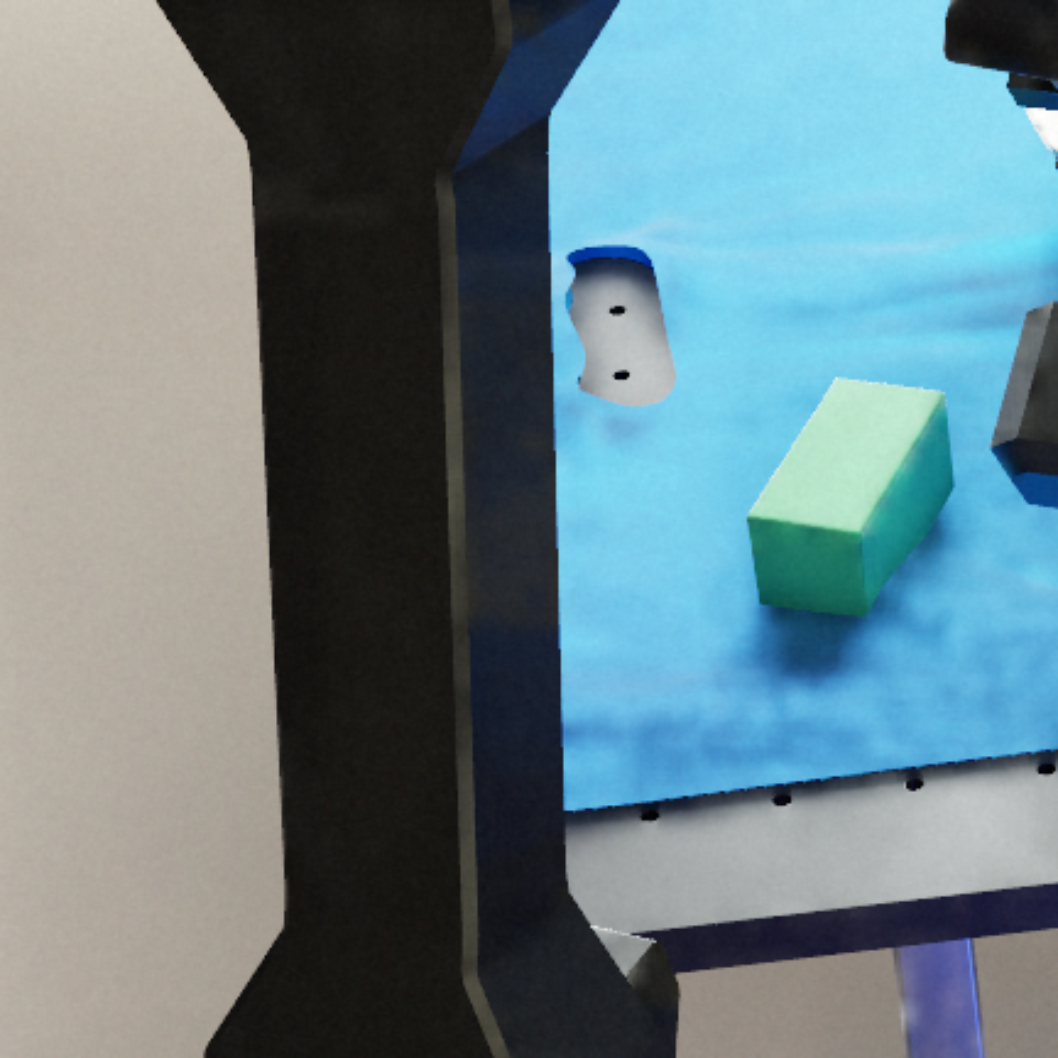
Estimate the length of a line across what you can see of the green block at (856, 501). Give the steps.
True span ~ 4.0 cm
Edge pixels: (786, 456), (920, 543)
Apparent span = sqrt((920 - 786)**2 + (543 - 456)**2) = 160 px
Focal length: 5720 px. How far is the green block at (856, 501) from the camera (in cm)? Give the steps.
Distance = focal length * true span / apparent span = 5720 * 4.0 / 160 = 143.0 cm
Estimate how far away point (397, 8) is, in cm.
90.7
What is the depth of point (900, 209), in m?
1.48
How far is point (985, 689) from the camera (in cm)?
130.4
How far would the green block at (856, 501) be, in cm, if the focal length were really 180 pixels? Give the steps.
Distance = focal length * true span / apparent span = 180 * 4.0 / 160 = 4.5 cm
